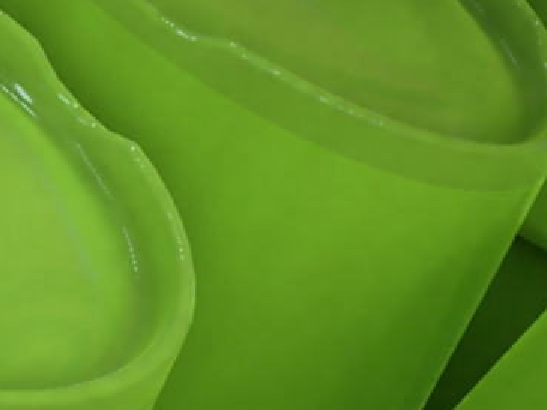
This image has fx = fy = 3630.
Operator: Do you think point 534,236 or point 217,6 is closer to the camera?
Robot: Point 217,6
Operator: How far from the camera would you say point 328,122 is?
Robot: ~448 mm
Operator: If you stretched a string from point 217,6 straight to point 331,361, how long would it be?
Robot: ~48 mm
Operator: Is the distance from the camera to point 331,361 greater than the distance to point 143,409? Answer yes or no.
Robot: Yes
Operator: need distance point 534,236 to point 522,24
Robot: ~46 mm
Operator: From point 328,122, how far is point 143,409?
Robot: ~71 mm
